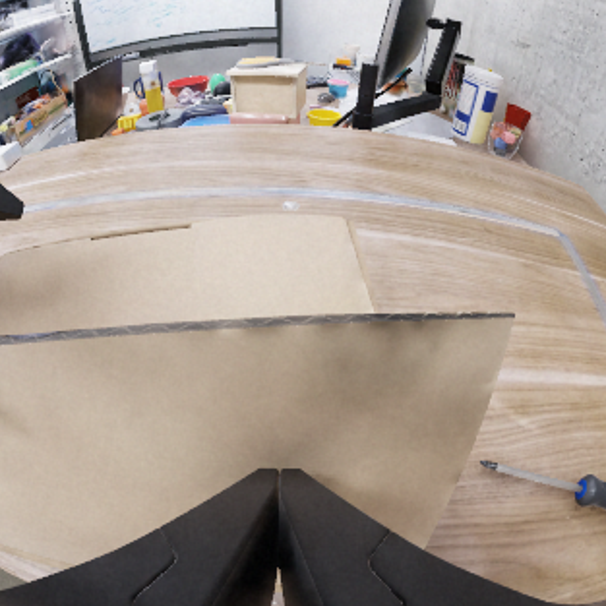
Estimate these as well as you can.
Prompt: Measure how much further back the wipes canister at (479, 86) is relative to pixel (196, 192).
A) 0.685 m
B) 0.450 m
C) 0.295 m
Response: C

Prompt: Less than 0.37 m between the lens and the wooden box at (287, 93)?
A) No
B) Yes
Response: A

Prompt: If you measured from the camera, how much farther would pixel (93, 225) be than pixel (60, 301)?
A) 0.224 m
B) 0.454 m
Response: A

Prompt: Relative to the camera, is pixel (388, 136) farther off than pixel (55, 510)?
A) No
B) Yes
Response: B

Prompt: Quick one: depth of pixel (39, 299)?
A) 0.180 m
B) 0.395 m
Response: A

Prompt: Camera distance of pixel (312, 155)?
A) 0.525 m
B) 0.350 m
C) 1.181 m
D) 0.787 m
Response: A

